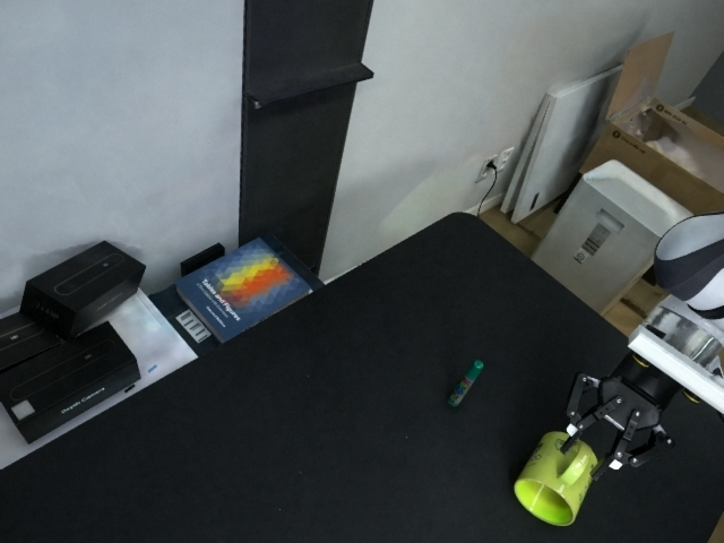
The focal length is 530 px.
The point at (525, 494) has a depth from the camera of 30.0 inches.
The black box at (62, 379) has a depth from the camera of 34.7 inches.
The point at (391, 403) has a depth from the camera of 32.5 inches.
